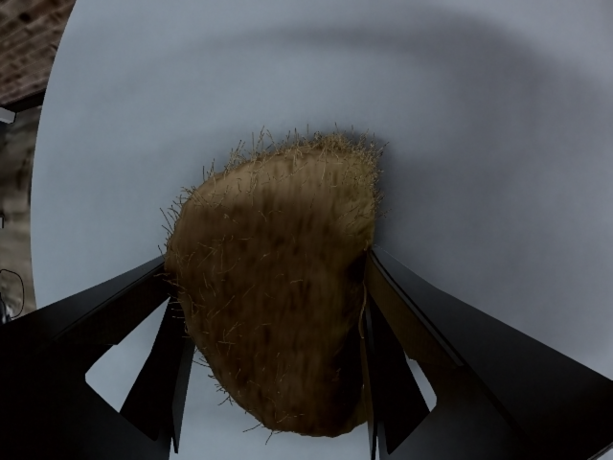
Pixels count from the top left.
Is it the case that the spot at x=54, y=182 lies farther from the camera than the brown hairy half-round chunk at x=274, y=275? Return a boolean.
True
Is it the case that the spot at x=397, y=398 is closer to the camera than the spot at x=471, y=58? Return a boolean.
True
Between the spot at x=154, y=5 and the spot at x=331, y=249, which is at greater depth?
The spot at x=154, y=5, by depth.
For my depth test, please say which of the spot at x=313, y=323 and the spot at x=43, y=160 is the farther object.
That would be the spot at x=43, y=160.
Checking: how far is the brown hairy half-round chunk at x=274, y=275 from the spot at x=313, y=323?
About 0.7 inches.
